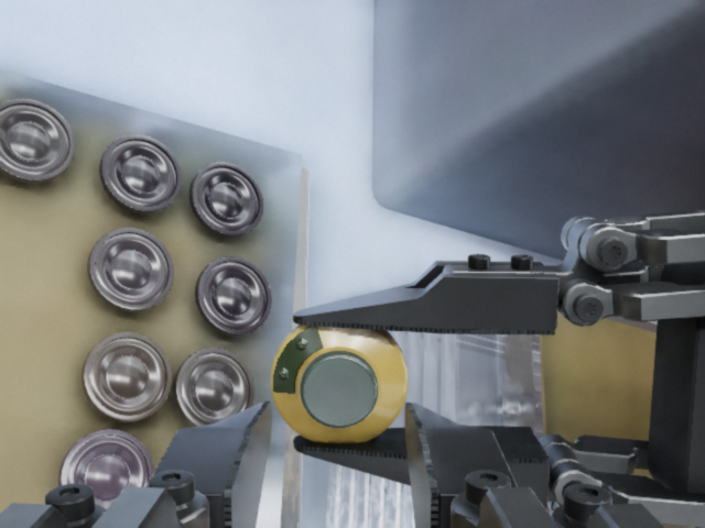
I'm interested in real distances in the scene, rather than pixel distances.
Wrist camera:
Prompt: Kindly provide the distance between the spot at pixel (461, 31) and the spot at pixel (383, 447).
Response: Approximately 0.282 m

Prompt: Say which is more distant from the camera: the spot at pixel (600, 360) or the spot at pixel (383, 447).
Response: The spot at pixel (600, 360)

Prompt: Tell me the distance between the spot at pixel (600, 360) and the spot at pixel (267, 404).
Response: Approximately 0.215 m

